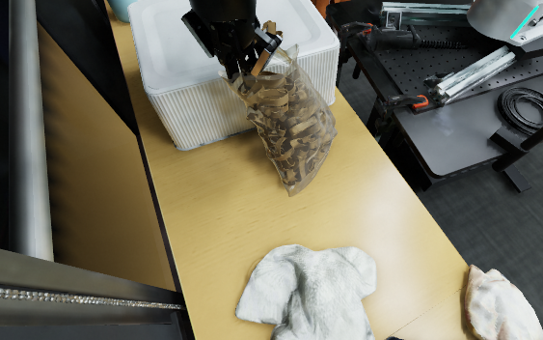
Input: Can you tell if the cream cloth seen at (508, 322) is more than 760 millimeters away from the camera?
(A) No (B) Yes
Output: A
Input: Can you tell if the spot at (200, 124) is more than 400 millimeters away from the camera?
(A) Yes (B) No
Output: A
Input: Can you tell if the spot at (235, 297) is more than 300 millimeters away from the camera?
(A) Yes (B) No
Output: A
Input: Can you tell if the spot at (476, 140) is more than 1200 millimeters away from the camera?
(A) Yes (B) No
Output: B
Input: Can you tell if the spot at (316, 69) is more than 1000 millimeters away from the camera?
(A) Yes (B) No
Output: B
